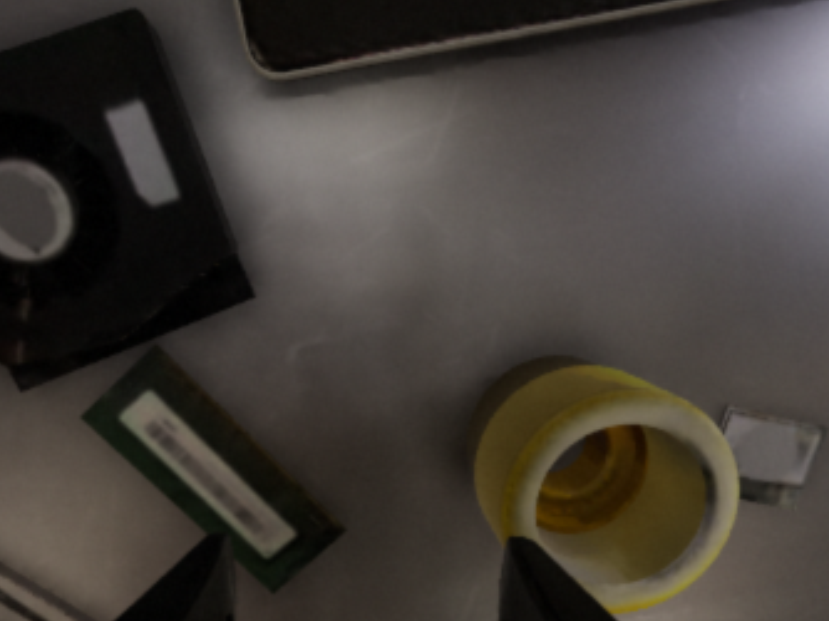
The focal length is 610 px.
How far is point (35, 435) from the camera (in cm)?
15.5
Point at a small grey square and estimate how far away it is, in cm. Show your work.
Location: (758, 448)
Endpoints: (756, 501), (775, 415)
Span in pixels = sqrt((775 - 756)^2 + (501 - 415)^2) = 88 px
True span: about 2.4 cm
Distance from the camera = focal length * true span / span in pixels = 610 * 2.4 / 88 = 16.6 cm
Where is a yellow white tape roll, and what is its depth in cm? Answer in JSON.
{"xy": [507, 488], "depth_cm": 12.0}
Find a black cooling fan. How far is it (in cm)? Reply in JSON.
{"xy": [33, 264], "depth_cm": 13.3}
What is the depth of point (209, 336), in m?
0.151
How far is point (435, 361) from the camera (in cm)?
15.5
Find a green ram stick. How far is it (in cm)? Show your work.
Location: (152, 406)
Endpoints: (118, 380), (307, 564)
Span in pixels = sqrt((307 - 118)^2 + (564 - 380)^2) = 264 px
True span: about 6.8 cm
Distance from the camera = focal length * true span / span in pixels = 610 * 6.8 / 264 = 15.7 cm
